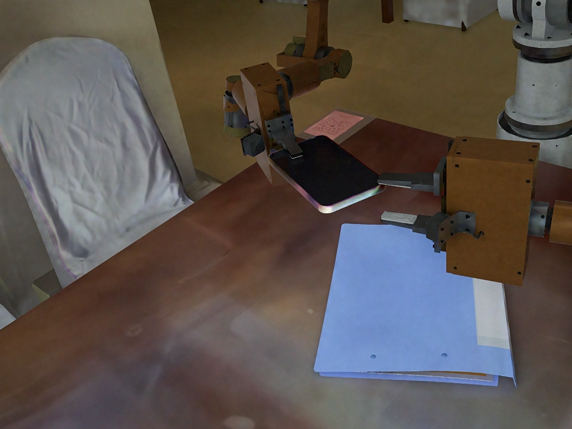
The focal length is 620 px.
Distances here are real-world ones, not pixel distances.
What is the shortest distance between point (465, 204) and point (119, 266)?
24.02 inches

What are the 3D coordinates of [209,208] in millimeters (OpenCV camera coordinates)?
(-139, -11, 1133)

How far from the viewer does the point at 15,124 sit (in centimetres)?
148.1

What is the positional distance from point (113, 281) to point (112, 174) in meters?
0.721

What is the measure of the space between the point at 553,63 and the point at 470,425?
701mm

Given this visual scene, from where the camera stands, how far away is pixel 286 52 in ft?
4.385

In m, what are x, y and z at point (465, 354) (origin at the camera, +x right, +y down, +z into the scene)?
(0.216, 0.169, 0.747)

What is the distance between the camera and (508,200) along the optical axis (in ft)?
2.035

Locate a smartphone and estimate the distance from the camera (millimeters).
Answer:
[329,173], 763 millimeters

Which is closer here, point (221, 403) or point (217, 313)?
point (221, 403)

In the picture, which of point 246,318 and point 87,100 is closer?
point 246,318

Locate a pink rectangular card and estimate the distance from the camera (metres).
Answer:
(338,117), 1.348 metres

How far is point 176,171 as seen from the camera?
177.7cm

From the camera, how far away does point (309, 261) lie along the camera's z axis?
0.969 meters

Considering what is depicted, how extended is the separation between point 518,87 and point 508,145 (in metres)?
0.617

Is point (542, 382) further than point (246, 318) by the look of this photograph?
No

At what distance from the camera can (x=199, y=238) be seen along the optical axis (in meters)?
1.061

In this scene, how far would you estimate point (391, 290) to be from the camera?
87.3cm

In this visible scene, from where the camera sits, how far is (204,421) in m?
0.752
